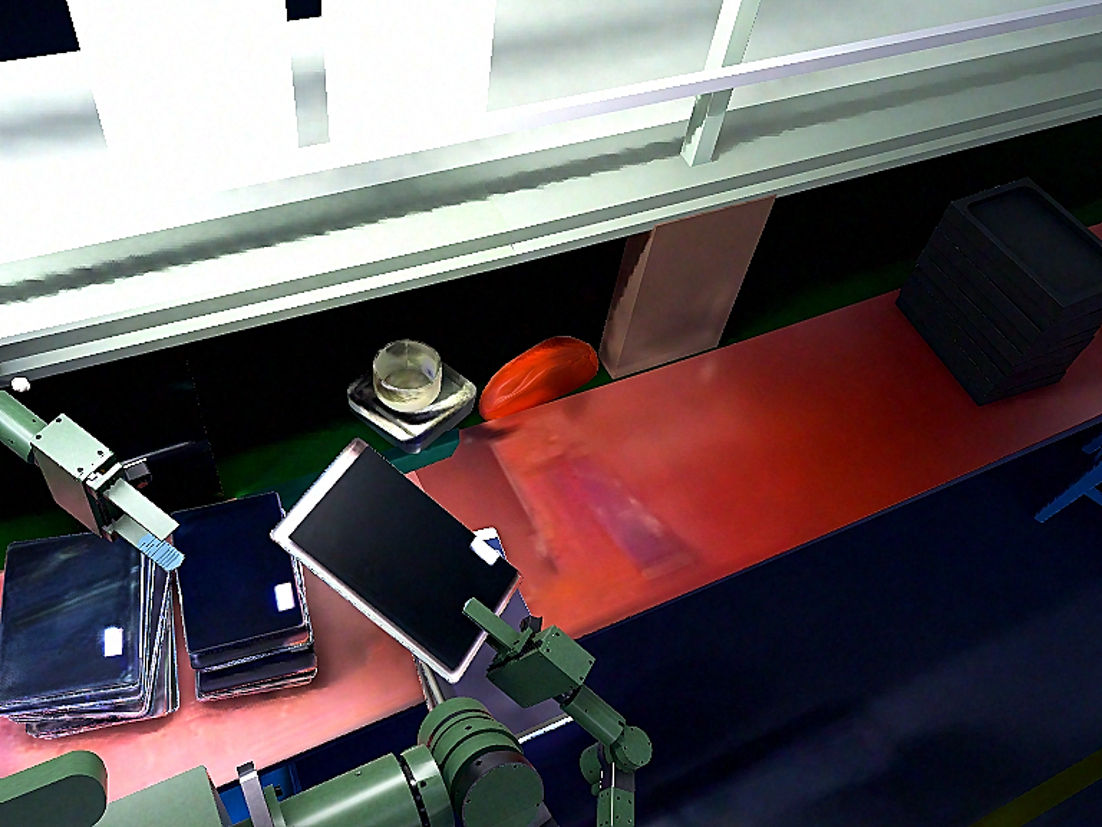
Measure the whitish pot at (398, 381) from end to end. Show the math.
Actual size ≈ 17.6 cm
Endpoints: (373, 363), (448, 430)
Size in pixels = √((448 - 373)² + (430 - 363)²) = 101 px
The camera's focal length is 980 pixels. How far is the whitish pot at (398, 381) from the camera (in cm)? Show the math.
Depth = focal length × actual size / size in pixels = 980 × 17.6 / 101 = 170.8 cm
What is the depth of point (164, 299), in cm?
126.9
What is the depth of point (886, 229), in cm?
222.2
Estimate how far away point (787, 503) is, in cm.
170.8
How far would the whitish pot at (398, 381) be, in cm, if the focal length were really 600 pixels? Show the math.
Depth = focal length × actual size / size in pixels = 600 × 17.6 / 101 = 104.6 cm
